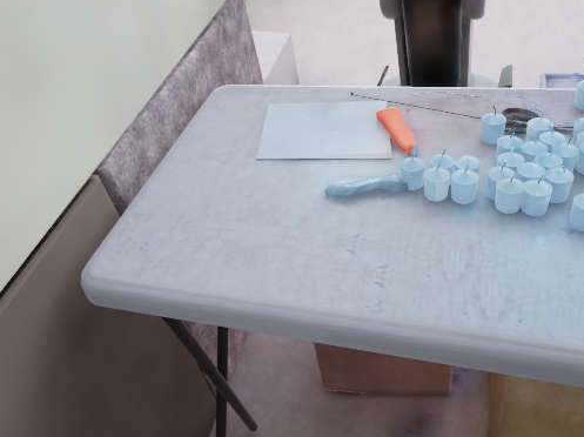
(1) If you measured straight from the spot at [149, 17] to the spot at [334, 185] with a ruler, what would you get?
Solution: Approximately 501 millimeters.
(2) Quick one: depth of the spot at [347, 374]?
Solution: 1401 millimeters, roughly.
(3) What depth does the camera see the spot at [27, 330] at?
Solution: About 790 millimeters.
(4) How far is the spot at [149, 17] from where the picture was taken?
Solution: Roughly 1030 millimeters.
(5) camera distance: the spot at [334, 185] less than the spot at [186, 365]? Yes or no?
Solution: yes
